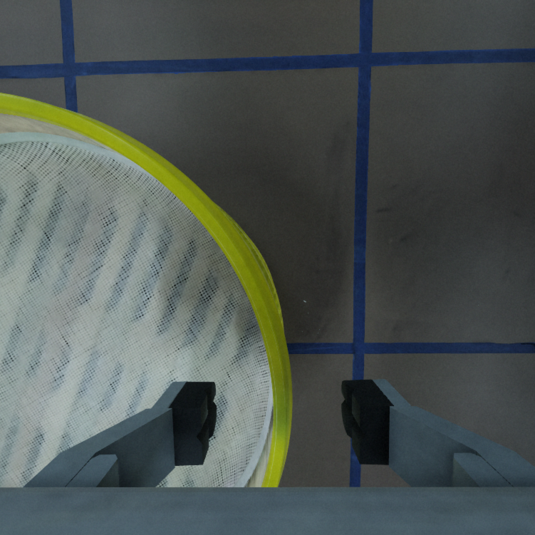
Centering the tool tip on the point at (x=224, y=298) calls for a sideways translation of 3 cm to the left.
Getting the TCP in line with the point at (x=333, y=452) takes 5 cm to the right and 13 cm down.
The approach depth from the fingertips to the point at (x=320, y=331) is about 12 cm.
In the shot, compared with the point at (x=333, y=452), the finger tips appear higher.
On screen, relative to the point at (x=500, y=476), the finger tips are higher.
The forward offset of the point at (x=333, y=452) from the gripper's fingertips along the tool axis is 12 cm.
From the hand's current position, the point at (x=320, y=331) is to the right.
